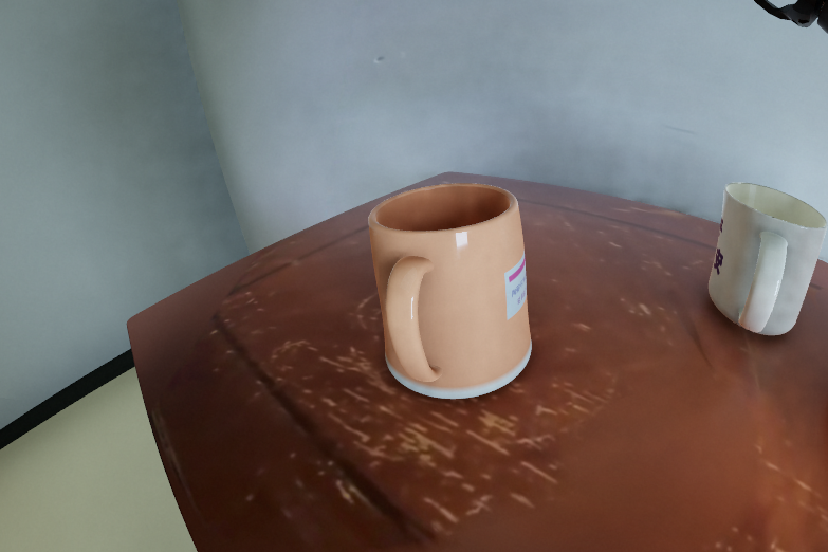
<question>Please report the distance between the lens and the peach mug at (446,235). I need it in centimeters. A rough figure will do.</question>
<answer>17</answer>
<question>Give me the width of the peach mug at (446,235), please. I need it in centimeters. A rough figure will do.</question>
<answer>8</answer>
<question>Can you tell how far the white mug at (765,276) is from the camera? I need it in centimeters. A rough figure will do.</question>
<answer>13</answer>
